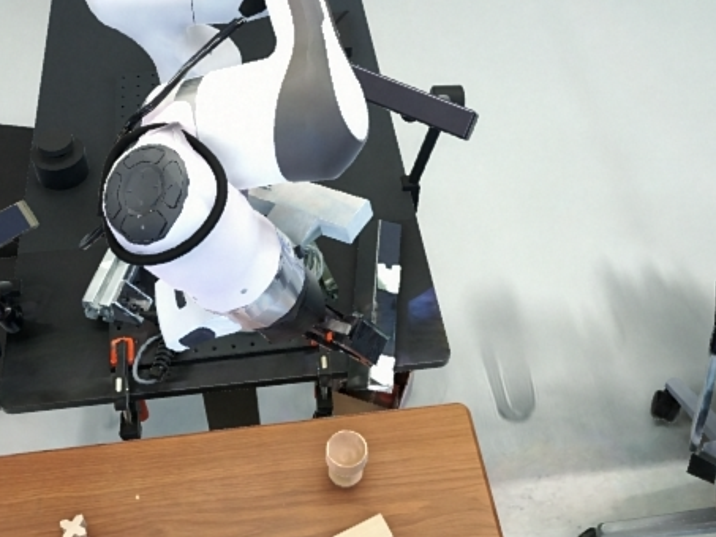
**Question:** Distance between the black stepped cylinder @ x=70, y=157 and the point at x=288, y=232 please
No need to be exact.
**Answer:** 0.74m

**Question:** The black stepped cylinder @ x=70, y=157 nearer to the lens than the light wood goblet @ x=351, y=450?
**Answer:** no

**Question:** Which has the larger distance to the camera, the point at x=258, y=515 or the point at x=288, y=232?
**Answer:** the point at x=258, y=515

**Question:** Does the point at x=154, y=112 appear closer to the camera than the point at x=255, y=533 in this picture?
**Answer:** yes

